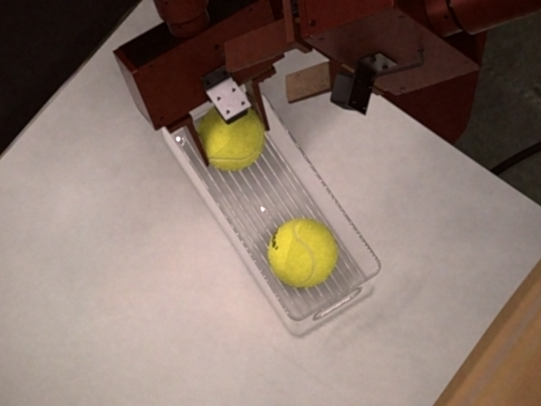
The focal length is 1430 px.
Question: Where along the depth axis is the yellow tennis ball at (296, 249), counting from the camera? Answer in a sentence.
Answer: It's about 1.33 m away.

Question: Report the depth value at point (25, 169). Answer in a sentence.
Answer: It's about 1.43 m away.

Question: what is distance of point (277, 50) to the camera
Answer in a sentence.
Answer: It's about 1.04 m away.

